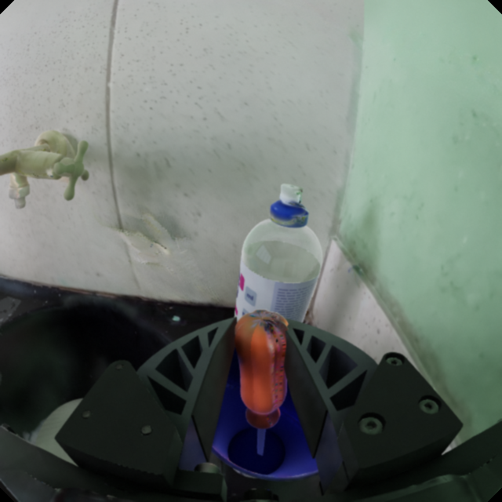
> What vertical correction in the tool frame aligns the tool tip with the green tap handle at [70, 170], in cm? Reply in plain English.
The TCP, moving up or down in the end effector's frame to center on the green tap handle at [70, 170], needs to go 10.4 centimetres up.
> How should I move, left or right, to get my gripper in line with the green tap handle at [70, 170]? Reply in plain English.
The green tap handle at [70, 170] is positioned to the gripper's left.
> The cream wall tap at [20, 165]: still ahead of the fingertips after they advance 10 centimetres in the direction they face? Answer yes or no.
no
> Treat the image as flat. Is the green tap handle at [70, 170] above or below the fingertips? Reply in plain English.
The green tap handle at [70, 170] appears above the fingertips in the image.
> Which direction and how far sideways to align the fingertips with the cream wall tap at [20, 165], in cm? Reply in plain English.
Centering the tool tip on the cream wall tap at [20, 165] calls for a sideways translation of 24.3 centimetres to the left.
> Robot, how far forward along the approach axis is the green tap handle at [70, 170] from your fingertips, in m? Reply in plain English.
Along the gripper's pointing direction, the green tap handle at [70, 170] lies ahead of the fingertips by 0.069 metres.
